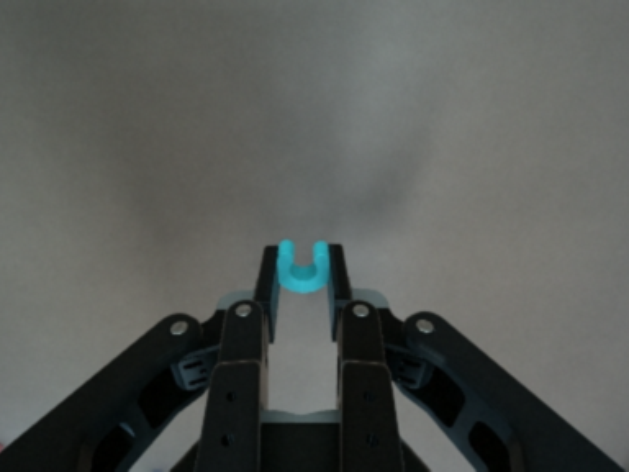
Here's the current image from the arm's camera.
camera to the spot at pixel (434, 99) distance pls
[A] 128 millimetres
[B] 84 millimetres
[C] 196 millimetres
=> [A] 128 millimetres
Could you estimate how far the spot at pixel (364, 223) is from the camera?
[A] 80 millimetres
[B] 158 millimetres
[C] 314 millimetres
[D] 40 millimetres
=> [B] 158 millimetres
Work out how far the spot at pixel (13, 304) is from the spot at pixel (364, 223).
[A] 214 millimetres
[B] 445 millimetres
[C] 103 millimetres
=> [A] 214 millimetres
